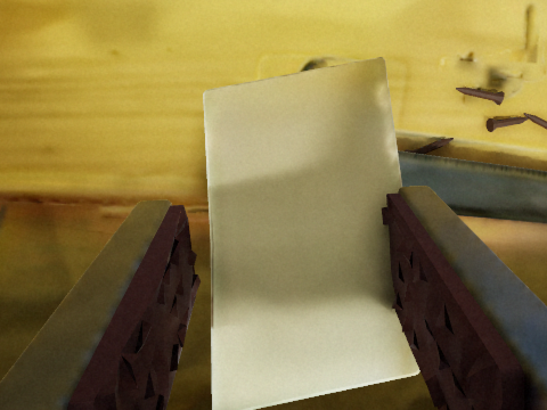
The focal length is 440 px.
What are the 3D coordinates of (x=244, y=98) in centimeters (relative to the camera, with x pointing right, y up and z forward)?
(-0.5, 1.8, 7.4)

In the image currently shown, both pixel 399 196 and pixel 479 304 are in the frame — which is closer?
pixel 479 304

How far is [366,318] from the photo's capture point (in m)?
0.067

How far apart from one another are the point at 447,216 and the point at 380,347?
23mm

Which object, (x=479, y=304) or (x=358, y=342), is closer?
(x=479, y=304)

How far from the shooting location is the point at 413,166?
8.97 inches

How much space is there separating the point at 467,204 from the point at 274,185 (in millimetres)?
191

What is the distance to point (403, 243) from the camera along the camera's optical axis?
6.0 cm

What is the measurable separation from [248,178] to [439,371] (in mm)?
40

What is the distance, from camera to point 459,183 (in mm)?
227

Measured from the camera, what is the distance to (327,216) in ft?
0.230

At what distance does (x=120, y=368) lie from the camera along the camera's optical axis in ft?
0.135

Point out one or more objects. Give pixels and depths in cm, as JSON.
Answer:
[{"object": "small pale block", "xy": [284, 312], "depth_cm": 6.8}, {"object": "rusty metal fastener", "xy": [491, 124], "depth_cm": 24.9}]

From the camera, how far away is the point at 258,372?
0.066 m

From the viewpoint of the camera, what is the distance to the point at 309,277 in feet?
0.225

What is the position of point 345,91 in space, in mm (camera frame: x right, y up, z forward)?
(12, 19, 74)

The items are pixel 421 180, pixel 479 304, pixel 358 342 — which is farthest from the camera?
pixel 421 180
